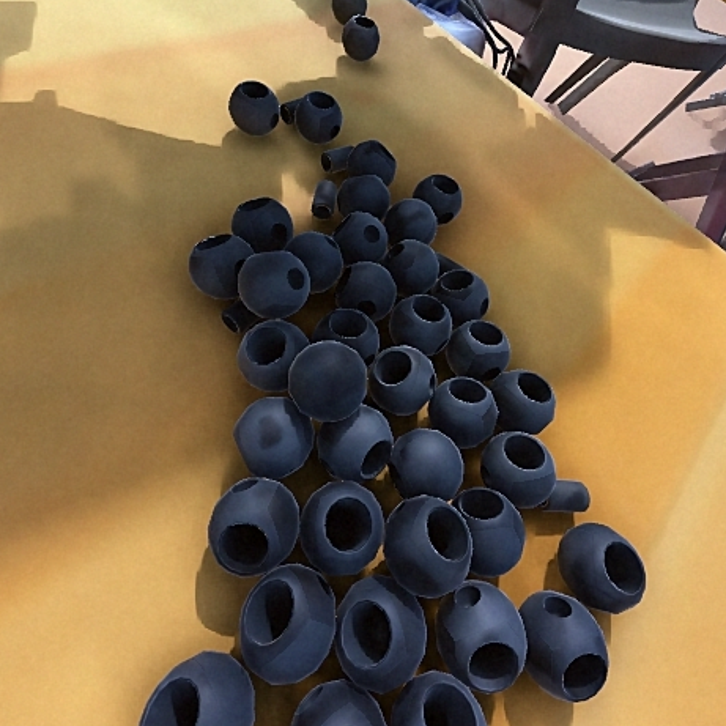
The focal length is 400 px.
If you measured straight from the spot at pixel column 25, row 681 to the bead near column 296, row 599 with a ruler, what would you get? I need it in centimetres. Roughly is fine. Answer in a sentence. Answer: Measured in 3D, the distance from the spot at pixel column 25, row 681 to the bead near column 296, row 599 is 5 cm.
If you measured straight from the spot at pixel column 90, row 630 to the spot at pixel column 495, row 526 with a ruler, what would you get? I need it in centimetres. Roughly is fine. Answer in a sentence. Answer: Measured in 3D, the distance from the spot at pixel column 90, row 630 to the spot at pixel column 495, row 526 is 8 cm.
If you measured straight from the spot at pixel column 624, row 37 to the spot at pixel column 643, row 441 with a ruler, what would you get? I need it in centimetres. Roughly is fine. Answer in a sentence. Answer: Measured in 3D, the distance from the spot at pixel column 624, row 37 to the spot at pixel column 643, row 441 is 88 cm.
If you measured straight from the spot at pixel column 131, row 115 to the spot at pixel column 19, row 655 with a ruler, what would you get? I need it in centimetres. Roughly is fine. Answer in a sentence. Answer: Measured in 3D, the distance from the spot at pixel column 131, row 115 to the spot at pixel column 19, row 655 is 15 cm.
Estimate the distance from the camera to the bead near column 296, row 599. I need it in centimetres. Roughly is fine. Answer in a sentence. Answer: The estimated depth of the bead near column 296, row 599 from the camera is 8 cm.
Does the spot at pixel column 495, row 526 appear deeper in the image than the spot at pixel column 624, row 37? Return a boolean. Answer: False
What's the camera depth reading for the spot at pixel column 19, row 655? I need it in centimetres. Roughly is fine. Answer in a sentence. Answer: Along the camera's viewing axis, the spot at pixel column 19, row 655 is 8 cm out.
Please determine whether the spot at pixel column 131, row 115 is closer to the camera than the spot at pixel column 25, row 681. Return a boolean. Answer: False
